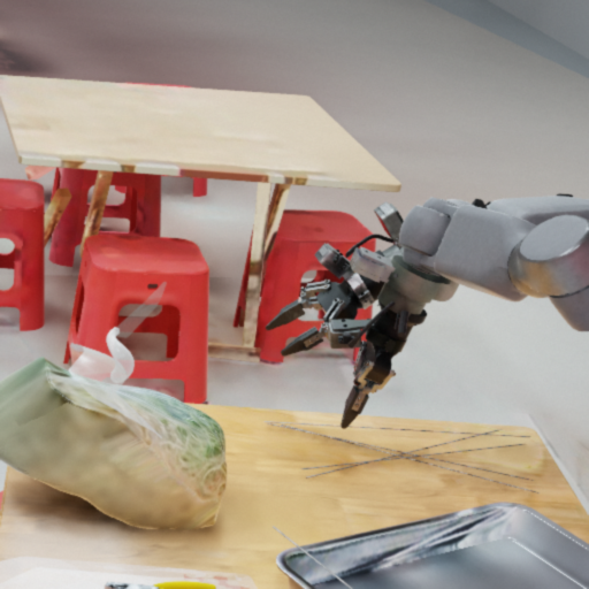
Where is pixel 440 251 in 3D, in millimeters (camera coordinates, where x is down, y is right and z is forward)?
(-55, 186, 2080)

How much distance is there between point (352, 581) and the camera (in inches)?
75.73

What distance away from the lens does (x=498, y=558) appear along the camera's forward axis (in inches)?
79.70

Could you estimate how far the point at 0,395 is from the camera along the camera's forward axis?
1971mm

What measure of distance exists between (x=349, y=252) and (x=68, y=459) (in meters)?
0.552

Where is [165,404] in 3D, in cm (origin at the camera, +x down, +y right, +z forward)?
(13.4, -15.8, 199.2)

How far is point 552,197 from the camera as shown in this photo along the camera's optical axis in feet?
7.860

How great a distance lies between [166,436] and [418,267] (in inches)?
17.62

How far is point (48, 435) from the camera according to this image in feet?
6.181

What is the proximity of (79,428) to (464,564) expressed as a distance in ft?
1.649

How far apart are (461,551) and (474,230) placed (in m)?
0.400

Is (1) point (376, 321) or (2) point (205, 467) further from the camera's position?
(1) point (376, 321)

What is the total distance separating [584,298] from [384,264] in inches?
16.22

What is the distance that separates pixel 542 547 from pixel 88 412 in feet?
1.966

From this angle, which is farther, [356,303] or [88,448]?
[356,303]

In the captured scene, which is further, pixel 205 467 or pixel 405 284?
pixel 405 284

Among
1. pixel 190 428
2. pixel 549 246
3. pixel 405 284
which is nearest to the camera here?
pixel 549 246

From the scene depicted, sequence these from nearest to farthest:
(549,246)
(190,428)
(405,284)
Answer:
(549,246), (190,428), (405,284)

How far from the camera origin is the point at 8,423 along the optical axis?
190.4 centimetres

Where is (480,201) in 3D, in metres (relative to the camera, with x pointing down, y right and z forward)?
(-0.133, 0.267, 2.343)

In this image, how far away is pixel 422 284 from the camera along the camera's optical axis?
215.8 cm

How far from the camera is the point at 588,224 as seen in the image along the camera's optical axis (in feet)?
5.964

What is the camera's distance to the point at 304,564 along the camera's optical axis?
1.894m
